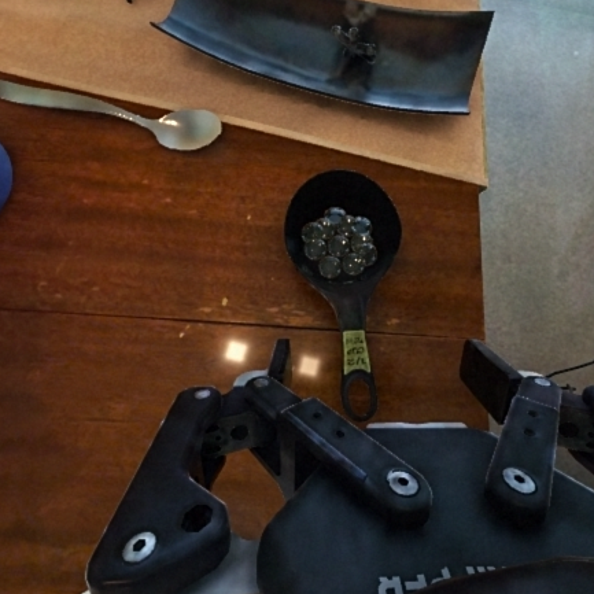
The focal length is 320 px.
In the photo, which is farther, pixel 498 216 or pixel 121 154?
pixel 498 216

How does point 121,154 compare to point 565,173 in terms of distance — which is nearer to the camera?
point 121,154

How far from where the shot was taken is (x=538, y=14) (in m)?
1.232

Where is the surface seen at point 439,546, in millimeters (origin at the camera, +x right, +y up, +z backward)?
(28, -48, -58)

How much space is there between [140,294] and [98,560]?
22.2 centimetres

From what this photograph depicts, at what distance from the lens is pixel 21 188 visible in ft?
0.937

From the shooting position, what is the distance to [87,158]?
28.8cm

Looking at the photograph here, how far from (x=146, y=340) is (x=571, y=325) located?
123.5cm

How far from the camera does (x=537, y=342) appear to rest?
3.114 ft

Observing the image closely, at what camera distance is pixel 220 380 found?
24.0cm

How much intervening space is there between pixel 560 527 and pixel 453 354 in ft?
0.611

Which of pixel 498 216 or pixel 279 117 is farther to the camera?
pixel 498 216

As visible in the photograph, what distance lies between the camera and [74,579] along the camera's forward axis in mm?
218

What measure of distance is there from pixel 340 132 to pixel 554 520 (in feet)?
0.949

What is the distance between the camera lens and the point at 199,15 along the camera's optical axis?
0.285 m

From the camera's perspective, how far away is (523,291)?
38.90 inches

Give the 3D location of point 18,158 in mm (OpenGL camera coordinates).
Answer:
(-225, 114, -292)
